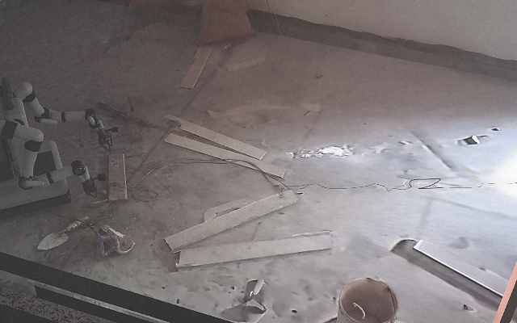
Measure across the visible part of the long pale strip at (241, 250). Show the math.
Real size ≈ 85.8 cm
Opposite edges: (179, 259), (330, 239)
Size in the image = √((330 − 179)² + (259 − 239)²) = 152 px
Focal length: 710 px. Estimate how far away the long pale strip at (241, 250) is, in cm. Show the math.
Distance = focal length × real size ÷ size in the image = 710 × 85.8 ÷ 152 = 400.8 cm
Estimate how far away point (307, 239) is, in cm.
404.6
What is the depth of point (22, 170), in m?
3.918
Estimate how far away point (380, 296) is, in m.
3.570
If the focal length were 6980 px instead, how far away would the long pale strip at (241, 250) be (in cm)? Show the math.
Distance = focal length × real size ÷ size in the image = 6980 × 85.8 ÷ 152 = 3940.0 cm
